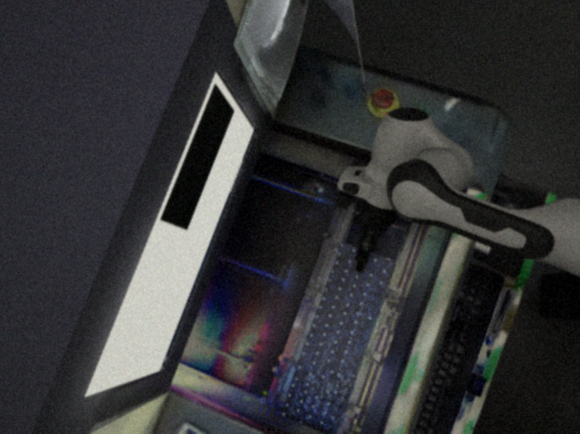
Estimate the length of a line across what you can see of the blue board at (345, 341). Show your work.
Actual size ~ 11.8 cm
Edge pixels: (311, 329), (365, 349)
Size in the image = sqrt((365 - 311)**2 + (349 - 329)**2) = 58 px
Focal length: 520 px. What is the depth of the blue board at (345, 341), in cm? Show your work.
Distance = focal length * actual size / size in the image = 520 * 11.8 / 58 = 105.8 cm
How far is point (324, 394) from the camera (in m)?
1.05
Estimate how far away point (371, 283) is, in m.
1.07
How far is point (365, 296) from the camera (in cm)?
107.1
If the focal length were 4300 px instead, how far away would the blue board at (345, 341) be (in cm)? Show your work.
Distance = focal length * actual size / size in the image = 4300 * 11.8 / 58 = 874.8 cm
